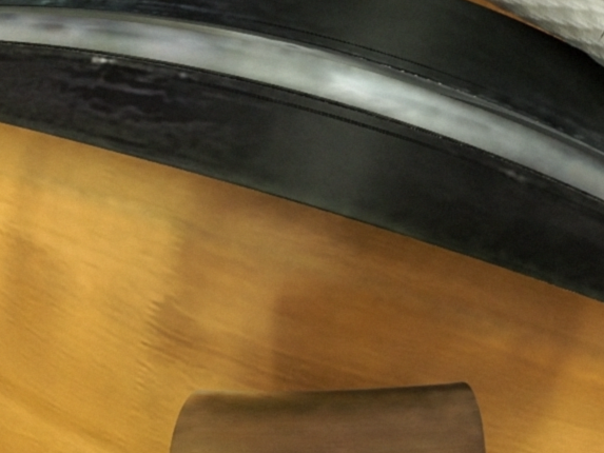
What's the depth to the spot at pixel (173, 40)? Approx. 11.8 cm
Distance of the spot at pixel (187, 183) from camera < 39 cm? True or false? True
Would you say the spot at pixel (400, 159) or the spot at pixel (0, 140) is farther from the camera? The spot at pixel (0, 140)
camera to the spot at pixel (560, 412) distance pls Approx. 15.3 cm
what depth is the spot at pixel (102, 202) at Approx. 17.2 cm
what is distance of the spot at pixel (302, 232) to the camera Approx. 16.3 cm
